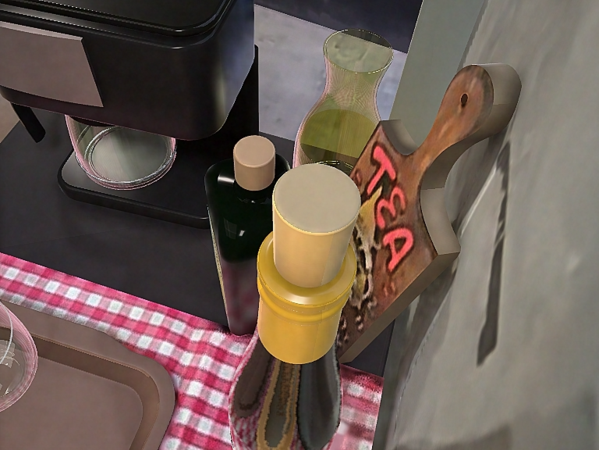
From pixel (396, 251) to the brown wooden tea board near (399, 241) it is 0.3 inches.
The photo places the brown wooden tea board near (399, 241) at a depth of 14.3 inches.
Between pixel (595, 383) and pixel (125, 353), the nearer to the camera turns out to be pixel (595, 383).
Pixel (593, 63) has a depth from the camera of 7.4 inches.
